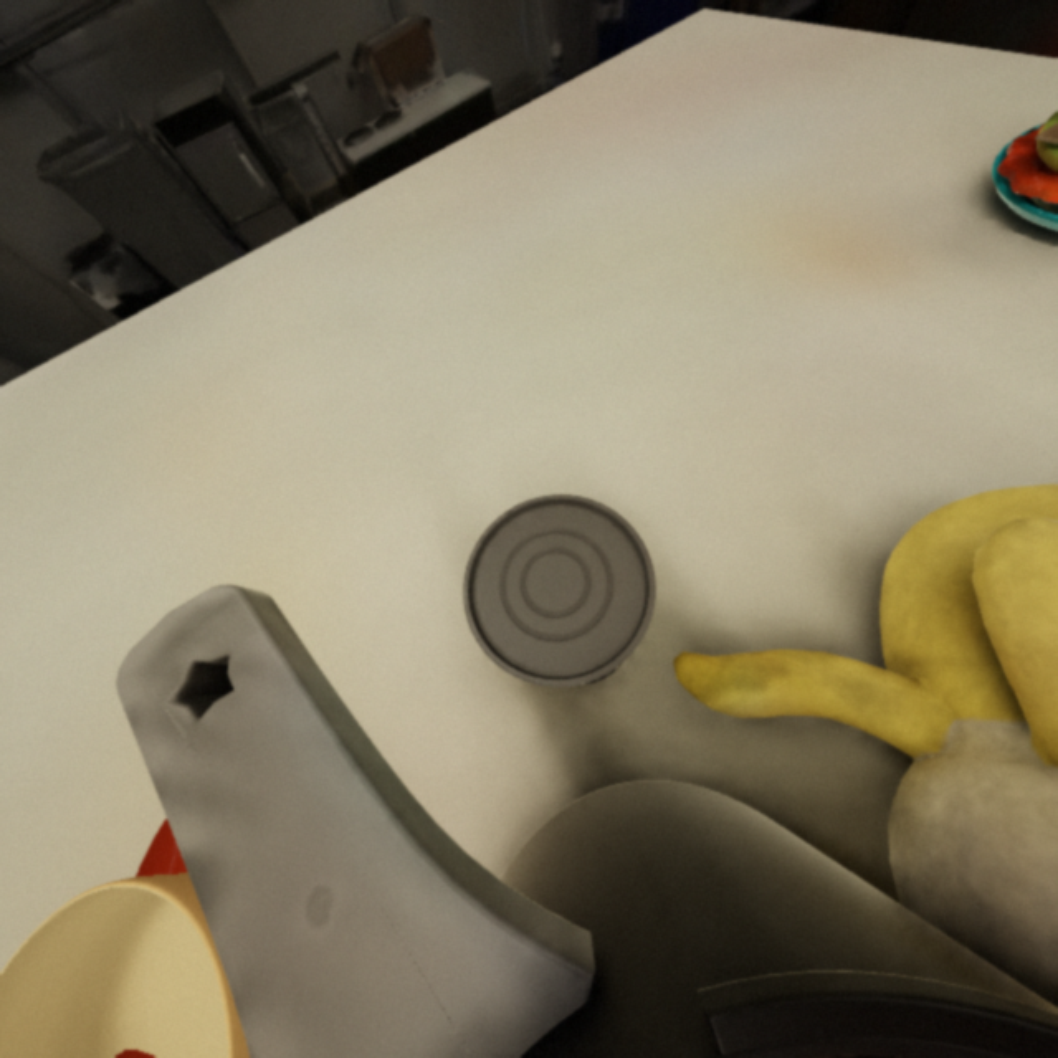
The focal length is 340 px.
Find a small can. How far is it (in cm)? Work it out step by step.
Position in the image: (548, 597)
Edges: (462, 590), (656, 590)
Span in pixels = 656 - 462 = 194 px
Physical span: about 4.3 cm
Distance from the camera = focal length * physical span / span in pixels = 340 * 4.3 / 194 = 7.5 cm
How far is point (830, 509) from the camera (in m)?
0.13
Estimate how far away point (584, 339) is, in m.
0.19
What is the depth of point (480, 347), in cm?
20.8
